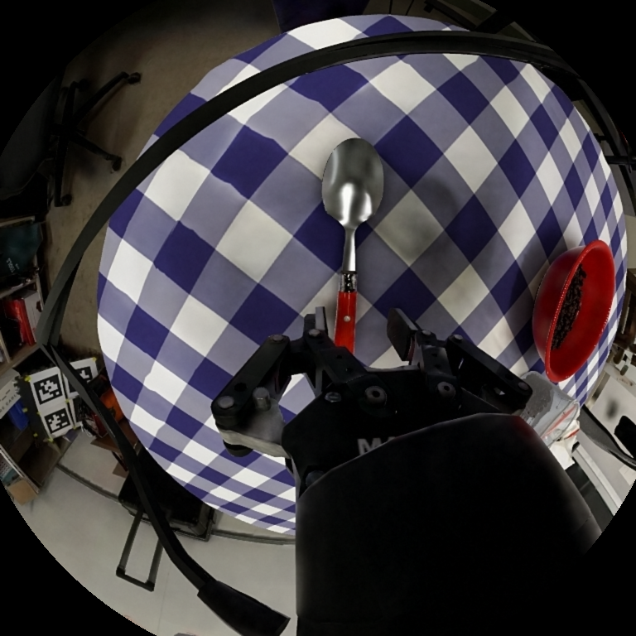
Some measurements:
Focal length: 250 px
The red bowl at [590, 304]: more than 8 centimeters from the lens or not?
[1] Yes
[2] No
[1]
What's the depth to the desk chair at [66, 201]?
[1] 38.7 centimeters
[2] 24.0 centimeters
[3] 62.2 centimeters
[3]
Tell me which of the spoon at [341, 188] and the point at [191, 387] is more distant from the lens.
[1] the point at [191, 387]
[2] the spoon at [341, 188]
[1]
What's farther from the viewpoint: the point at [232, 214] or the point at [96, 431]?
[1] the point at [96, 431]
[2] the point at [232, 214]
[1]
